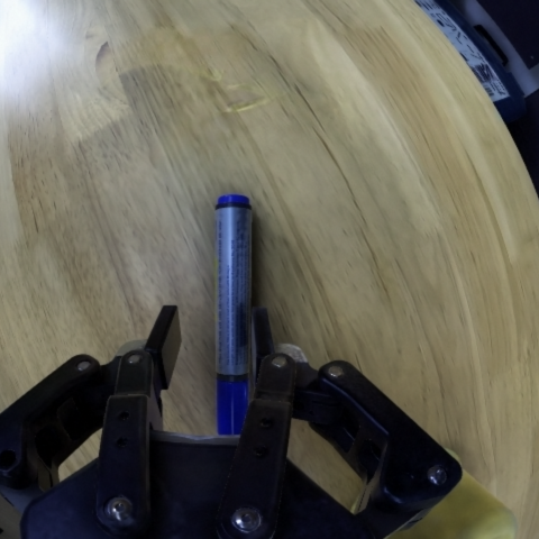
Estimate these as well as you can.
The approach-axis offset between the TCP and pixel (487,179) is 4.9 cm.
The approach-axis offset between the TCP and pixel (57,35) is 11.4 cm.
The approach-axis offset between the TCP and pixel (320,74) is 7.8 cm.
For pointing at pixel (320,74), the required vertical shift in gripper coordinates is up.
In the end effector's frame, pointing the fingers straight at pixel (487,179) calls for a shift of 19.2 cm to the right and 7.9 cm up.
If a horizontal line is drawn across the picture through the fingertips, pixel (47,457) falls below it.
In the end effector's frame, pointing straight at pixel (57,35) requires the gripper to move up.
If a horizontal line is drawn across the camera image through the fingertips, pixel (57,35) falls above it.
